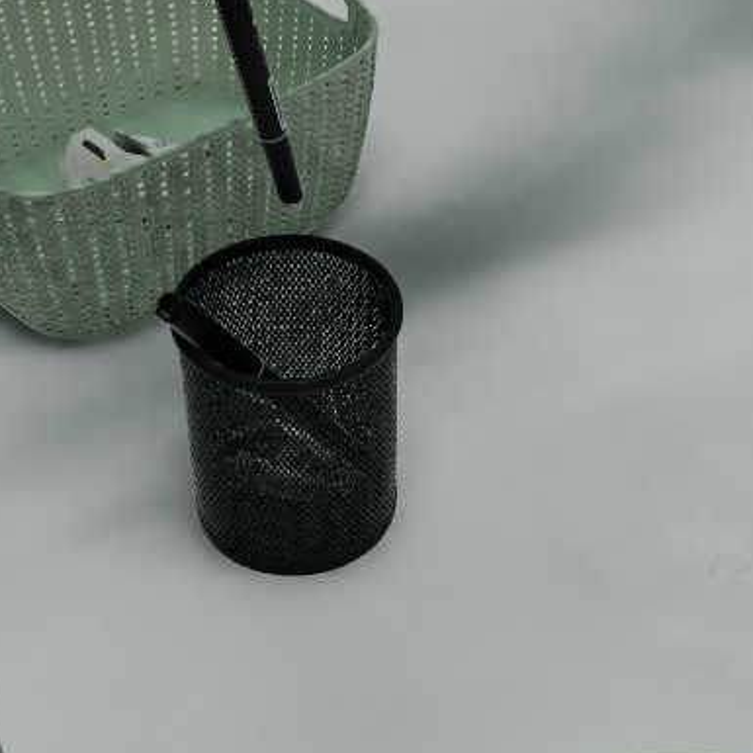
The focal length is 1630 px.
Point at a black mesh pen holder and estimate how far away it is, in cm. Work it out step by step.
Location: (341, 531)
Opposite edges: (286, 235), (286, 576)
Apparent size = 576 − 235 = 341 px
Actual size ≈ 13.0 cm
Distance from the camera = focal length × actual size ÷ apparent size = 1630 × 13.0 ÷ 341 = 62.1 cm
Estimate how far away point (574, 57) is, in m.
0.904
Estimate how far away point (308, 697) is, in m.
0.588
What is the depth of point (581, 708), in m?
0.590
